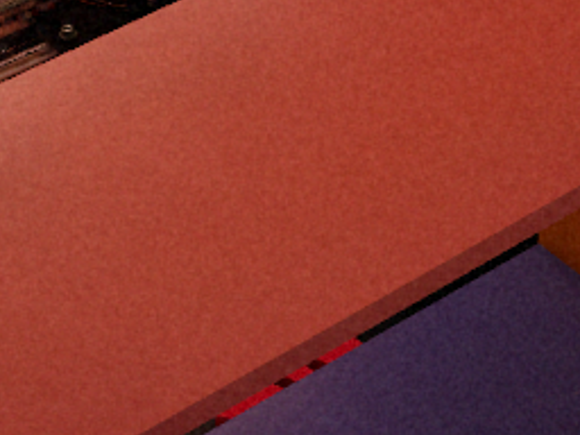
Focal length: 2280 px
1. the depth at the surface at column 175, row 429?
80.0 centimeters
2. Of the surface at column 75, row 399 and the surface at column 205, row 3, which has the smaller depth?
the surface at column 75, row 399
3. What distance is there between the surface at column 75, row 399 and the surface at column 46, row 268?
7.0 centimeters
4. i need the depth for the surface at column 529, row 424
114.0 centimeters
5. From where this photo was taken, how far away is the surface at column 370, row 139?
90.2 centimeters
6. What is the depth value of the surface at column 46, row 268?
85.4 centimeters
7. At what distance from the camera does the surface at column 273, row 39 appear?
95.3 centimeters
